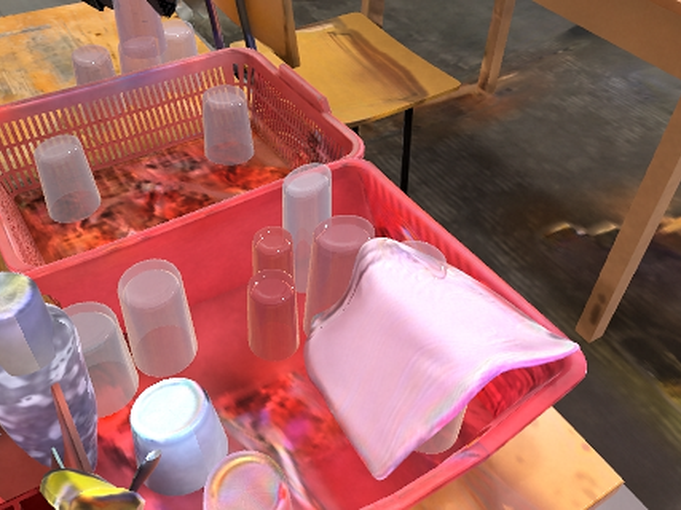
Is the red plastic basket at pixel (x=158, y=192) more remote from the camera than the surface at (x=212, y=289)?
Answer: yes
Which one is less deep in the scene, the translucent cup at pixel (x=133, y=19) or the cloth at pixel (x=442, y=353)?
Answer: The cloth sits closer.
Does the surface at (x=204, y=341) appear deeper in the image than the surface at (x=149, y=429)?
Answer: yes
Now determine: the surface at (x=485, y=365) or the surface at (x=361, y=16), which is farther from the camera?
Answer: The surface at (x=361, y=16) is more distant.
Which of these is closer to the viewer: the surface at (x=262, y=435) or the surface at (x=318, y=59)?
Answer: It looks like the surface at (x=262, y=435) is nearer.
